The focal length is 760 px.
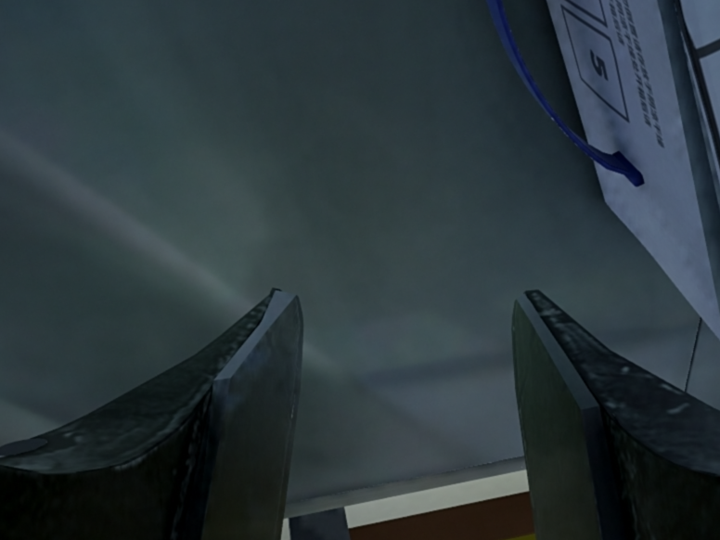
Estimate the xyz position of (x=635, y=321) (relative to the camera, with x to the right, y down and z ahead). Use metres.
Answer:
(0.122, 0.023, 0.332)

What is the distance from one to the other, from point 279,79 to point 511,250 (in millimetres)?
114

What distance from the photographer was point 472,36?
0.817 ft

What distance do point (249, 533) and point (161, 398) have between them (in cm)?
2.7

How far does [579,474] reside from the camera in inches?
3.58

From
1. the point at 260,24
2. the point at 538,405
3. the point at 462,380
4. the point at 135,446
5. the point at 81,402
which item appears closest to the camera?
the point at 135,446

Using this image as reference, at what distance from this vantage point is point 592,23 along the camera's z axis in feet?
0.69

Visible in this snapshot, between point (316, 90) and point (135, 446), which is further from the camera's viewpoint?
point (316, 90)

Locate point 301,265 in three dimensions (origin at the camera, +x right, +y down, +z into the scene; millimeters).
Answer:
(-22, -1, 288)

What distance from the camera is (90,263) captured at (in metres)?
0.27

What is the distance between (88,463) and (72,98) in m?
0.20

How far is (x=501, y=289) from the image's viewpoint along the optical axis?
31.0cm

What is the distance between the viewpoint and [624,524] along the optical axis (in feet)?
0.27

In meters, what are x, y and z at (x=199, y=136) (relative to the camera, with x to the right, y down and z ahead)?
(-0.053, -0.044, 0.254)

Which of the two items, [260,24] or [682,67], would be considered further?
[260,24]

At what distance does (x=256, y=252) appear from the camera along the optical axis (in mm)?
282

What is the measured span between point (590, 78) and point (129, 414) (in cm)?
18.9

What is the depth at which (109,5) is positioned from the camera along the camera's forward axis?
0.745 feet

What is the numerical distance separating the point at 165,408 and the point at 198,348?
0.708 ft

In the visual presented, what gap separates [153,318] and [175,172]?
63 millimetres

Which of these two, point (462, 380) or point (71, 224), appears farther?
point (462, 380)

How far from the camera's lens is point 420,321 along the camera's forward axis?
0.31m

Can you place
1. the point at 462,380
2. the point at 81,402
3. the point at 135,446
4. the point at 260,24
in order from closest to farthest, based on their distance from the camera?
the point at 135,446 < the point at 260,24 < the point at 81,402 < the point at 462,380
